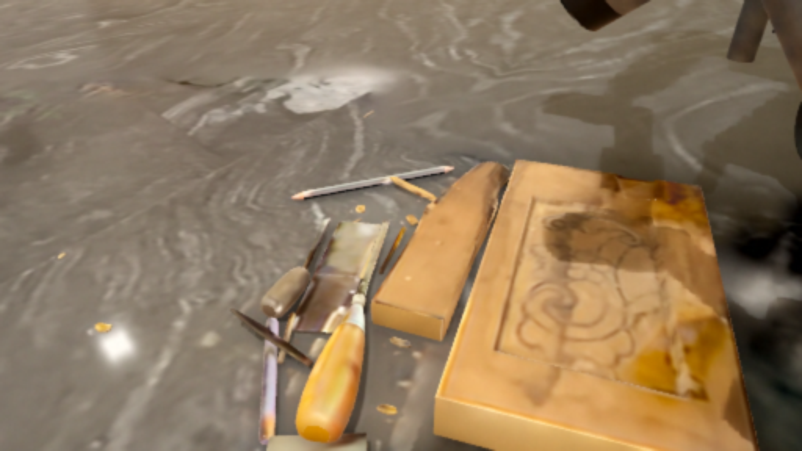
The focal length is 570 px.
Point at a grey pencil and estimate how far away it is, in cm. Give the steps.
Pixel: (428, 171)
Edges: (289, 198), (454, 167)
Apparent size = √((454 − 289)² + (198 − 167)²) = 168 px
Actual size ≈ 17.7 cm
Depth = focal length × actual size / apparent size = 570 × 17.7 / 168 = 60.1 cm
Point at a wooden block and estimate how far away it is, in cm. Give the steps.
Pixel: (437, 235)
Edges: (413, 234), (474, 259)
Apparent size = √((474 − 413)² + (259 − 234)²) = 66 px
Actual size ≈ 5.5 cm
Depth = focal length × actual size / apparent size = 570 × 5.5 / 66 = 47.5 cm
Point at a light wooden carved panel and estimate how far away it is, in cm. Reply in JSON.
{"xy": [552, 367], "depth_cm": 34.6}
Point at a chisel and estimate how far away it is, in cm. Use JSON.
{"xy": [340, 367], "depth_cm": 35.1}
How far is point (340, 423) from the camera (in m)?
0.327
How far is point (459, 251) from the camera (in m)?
0.465
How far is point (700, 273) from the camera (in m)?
0.421
